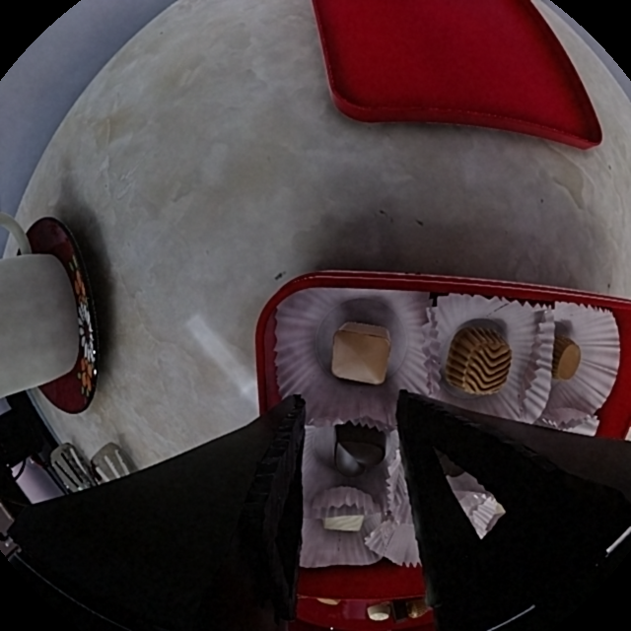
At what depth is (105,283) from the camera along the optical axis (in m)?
0.144

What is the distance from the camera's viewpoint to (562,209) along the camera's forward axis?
0.342 feet

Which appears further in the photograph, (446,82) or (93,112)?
(93,112)

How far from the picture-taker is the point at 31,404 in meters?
0.185

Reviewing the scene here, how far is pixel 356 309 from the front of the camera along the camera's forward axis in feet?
0.404

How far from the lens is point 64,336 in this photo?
12.8 centimetres

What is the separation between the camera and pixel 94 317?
12.8cm

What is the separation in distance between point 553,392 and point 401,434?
12.2 centimetres

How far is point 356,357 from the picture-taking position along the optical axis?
0.112m

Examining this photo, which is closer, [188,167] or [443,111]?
[443,111]

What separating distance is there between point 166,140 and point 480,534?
328 mm

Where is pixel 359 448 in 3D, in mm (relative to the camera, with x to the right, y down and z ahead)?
(21, 65, 120)

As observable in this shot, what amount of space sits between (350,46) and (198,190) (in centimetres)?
12.4

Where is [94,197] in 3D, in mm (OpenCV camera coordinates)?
(-158, -84, 134)

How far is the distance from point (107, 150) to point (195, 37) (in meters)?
0.104

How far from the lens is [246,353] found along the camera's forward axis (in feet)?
0.457
